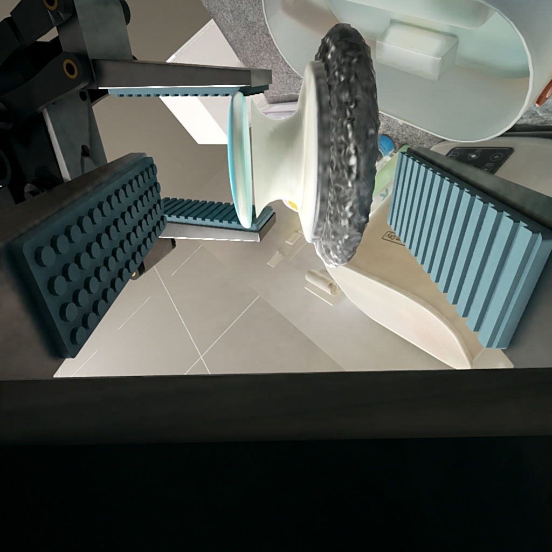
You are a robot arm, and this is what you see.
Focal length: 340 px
Only counting the approach direction, pixel (382,313) is forward of the fingertip plane by 0.292 m.
Only counting the approach direction, pixel (39,69) is forward of the fingertip plane by 0.072 m.
Only counting the approach direction, pixel (149,76) is forward of the fingertip plane by 0.034 m.
The up/down move of the end effector in its own frame that lines it up with pixel (39,69) is 0.032 m up.
